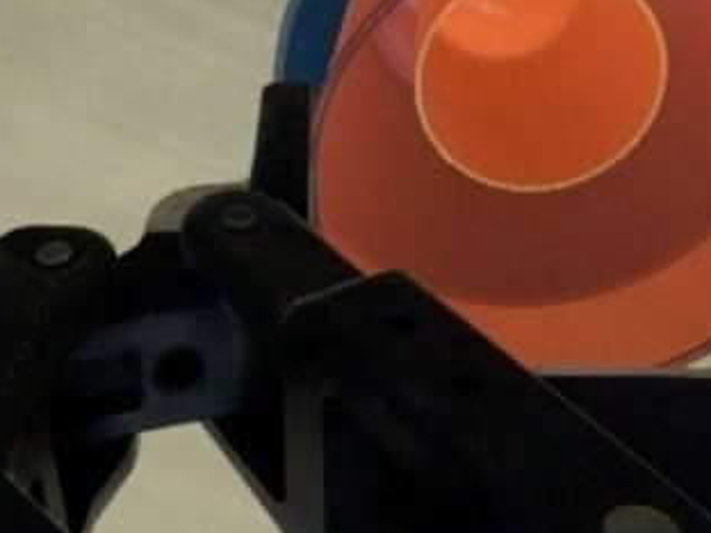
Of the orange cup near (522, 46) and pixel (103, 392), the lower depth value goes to pixel (103, 392).
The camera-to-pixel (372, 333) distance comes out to 9.3 centimetres.
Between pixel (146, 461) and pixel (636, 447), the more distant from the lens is pixel (146, 461).
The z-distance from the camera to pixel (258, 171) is 13.3 centimetres.
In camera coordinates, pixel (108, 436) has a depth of 12.0 centimetres.
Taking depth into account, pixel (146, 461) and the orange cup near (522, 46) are 21.5 centimetres apart.
